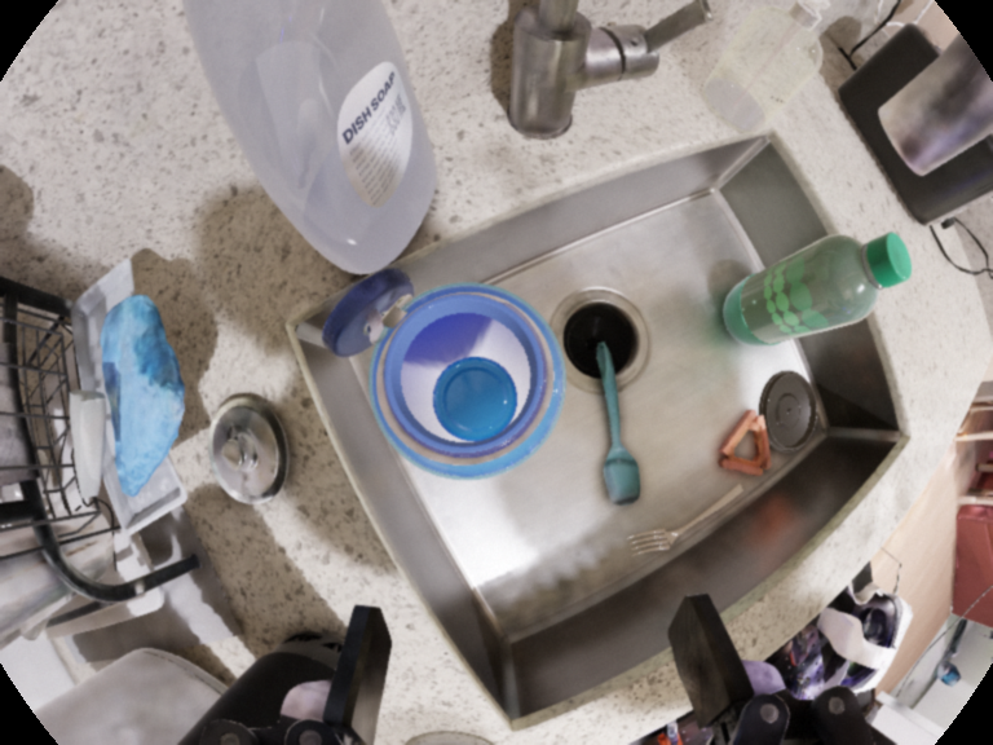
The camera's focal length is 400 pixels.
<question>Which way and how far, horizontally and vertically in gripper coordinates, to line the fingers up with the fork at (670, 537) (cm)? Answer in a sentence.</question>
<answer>In the end effector's frame, pointing the fingers straight at the fork at (670, 537) calls for a shift of 19.2 cm to the right and 22.1 cm down.</answer>
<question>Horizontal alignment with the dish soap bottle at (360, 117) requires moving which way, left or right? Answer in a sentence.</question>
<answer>For alignment with the dish soap bottle at (360, 117), the direction of travel is left.</answer>
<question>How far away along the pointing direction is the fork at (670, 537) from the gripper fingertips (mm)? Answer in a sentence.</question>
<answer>The remaining forward travel before the fingers are even with the fork at (670, 537) is 234 mm.</answer>
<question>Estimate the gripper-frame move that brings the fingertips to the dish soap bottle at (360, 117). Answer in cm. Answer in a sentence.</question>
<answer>Measured from the fingertips in the gripper's frame, the dish soap bottle at (360, 117) lies 7.3 cm to the left, 15.9 cm up and 10.1 cm forward.</answer>
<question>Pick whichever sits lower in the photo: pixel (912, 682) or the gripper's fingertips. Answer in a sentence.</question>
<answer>Pixel (912, 682) is lower in the photo.</answer>
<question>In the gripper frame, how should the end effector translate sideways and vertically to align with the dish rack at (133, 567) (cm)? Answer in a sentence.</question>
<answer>The in-plane displacement from the gripper axis to the dish rack at (133, 567) amounts to 32.6 cm to the left and 13.1 cm down.</answer>
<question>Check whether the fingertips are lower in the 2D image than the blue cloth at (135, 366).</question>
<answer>Yes.</answer>
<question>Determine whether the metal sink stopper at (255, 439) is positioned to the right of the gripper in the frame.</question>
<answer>no</answer>
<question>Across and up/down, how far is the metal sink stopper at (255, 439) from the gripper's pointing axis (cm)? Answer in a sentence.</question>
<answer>The sideways and vertical offset from the gripper's axis to the metal sink stopper at (255, 439) is 18.8 cm to the left and 3.2 cm down.</answer>
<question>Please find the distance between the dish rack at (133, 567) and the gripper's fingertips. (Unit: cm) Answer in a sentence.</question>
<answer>The dish rack at (133, 567) lies roughly 35.7 cm from the fingertips.</answer>
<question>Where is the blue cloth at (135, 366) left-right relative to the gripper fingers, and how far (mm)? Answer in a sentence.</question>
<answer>In the left-right direction, the blue cloth at (135, 366) is displaced from the claw by 238 mm to the left.</answer>
